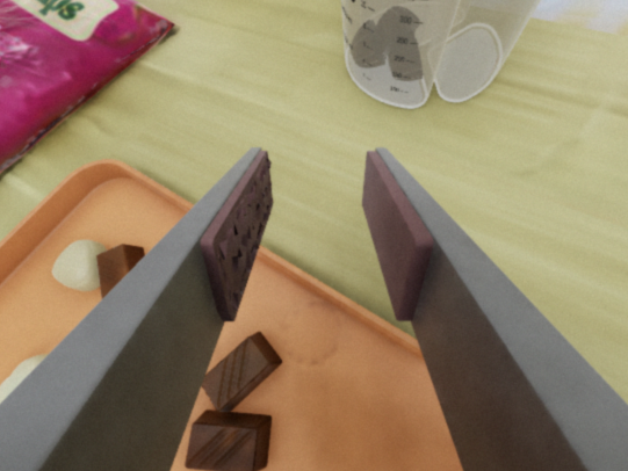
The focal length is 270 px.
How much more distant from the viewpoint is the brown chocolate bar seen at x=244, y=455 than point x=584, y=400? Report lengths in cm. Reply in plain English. 9.9 cm farther.
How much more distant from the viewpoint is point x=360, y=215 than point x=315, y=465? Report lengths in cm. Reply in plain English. 4.8 cm farther.
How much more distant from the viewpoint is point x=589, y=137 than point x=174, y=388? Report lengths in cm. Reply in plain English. 13.8 cm farther.
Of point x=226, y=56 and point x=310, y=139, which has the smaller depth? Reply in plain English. That would be point x=310, y=139.
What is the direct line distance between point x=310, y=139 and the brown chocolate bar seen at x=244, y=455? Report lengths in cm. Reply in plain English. Best guess: 19.1 cm.
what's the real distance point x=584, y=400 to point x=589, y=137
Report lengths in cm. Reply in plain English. Just about 23.4 cm.
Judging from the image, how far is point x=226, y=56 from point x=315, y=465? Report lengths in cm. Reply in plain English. Somewhere around 30.8 cm.
